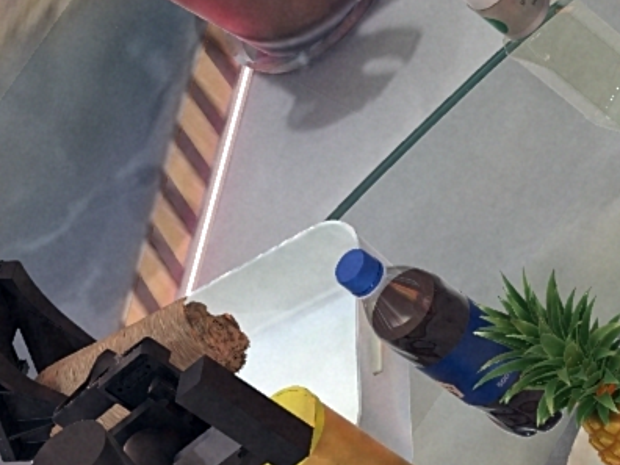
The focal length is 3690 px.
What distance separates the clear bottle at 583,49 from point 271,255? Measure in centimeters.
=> 33
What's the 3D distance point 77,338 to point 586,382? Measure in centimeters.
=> 35
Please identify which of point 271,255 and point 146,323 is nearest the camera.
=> point 146,323
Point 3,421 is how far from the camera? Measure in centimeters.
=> 252
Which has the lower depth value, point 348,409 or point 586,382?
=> point 586,382
